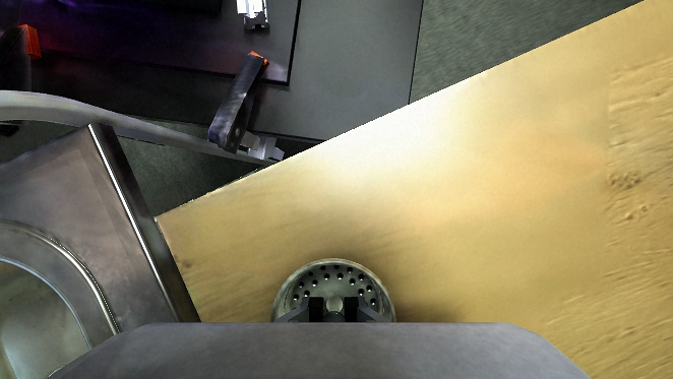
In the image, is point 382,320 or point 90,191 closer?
point 382,320

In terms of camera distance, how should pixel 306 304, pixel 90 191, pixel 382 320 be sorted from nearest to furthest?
pixel 382 320
pixel 306 304
pixel 90 191

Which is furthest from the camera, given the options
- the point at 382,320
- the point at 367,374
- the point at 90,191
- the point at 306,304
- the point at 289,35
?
the point at 289,35

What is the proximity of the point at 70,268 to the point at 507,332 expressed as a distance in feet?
0.97

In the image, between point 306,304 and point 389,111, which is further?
point 389,111

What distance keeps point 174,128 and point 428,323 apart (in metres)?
1.31

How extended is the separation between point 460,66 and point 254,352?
1294 millimetres

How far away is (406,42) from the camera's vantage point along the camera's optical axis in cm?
26.9

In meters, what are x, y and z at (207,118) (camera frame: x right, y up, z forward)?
(-0.145, 0.082, 0.277)

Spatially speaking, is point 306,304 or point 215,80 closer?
point 306,304

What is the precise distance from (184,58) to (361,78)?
19.4 cm

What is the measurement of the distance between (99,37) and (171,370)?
349 mm

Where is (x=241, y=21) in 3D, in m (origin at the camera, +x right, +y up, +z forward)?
(-0.103, 0.183, 0.261)

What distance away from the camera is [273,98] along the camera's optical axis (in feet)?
0.90

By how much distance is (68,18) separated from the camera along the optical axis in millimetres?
266

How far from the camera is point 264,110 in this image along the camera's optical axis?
10.83 inches

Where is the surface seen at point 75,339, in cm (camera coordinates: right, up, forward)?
(-36.4, -20.9, 35.8)

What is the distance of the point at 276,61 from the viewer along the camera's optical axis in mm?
261

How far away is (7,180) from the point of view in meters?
0.20

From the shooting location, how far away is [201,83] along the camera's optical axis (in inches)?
10.88

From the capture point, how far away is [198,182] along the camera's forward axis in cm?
112.3

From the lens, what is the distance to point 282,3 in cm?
25.9

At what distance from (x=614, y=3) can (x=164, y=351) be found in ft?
6.09
